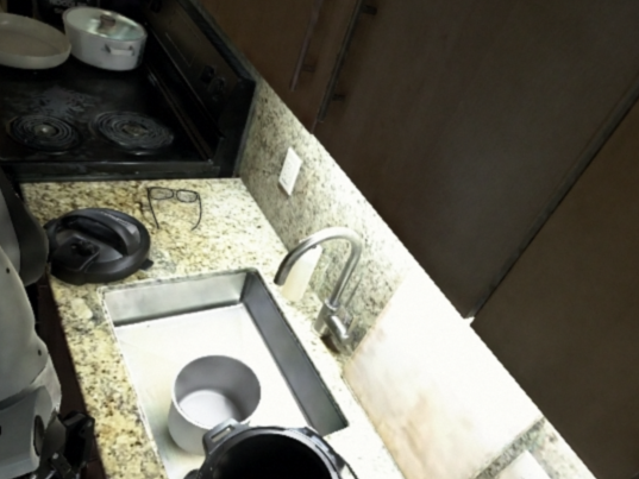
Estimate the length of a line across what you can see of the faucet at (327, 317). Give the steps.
Physical span ≈ 8.0 cm
Opposite edges: (318, 313), (346, 326)
Apparent span = sqrt((346 - 318)^2 + (326 - 313)^2) = 31 px
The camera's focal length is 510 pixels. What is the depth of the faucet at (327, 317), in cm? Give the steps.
Distance from the camera = focal length * physical span / apparent span = 510 * 8.0 / 31 = 131.6 cm
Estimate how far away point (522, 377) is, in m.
0.56
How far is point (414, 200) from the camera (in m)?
0.66
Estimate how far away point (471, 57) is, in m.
0.56
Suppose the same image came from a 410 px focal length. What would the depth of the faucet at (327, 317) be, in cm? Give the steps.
Distance from the camera = focal length * physical span / apparent span = 410 * 8.0 / 31 = 105.8 cm
